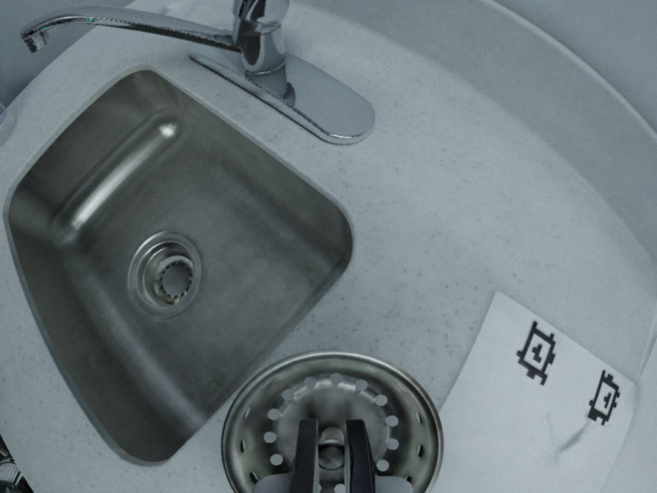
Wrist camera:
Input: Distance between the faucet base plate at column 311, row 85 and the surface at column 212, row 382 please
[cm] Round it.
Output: My estimate is 33 cm.
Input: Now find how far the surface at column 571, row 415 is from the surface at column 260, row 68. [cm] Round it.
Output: That's roughly 40 cm.
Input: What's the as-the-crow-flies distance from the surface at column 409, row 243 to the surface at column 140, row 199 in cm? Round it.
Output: Straight line: 39 cm.
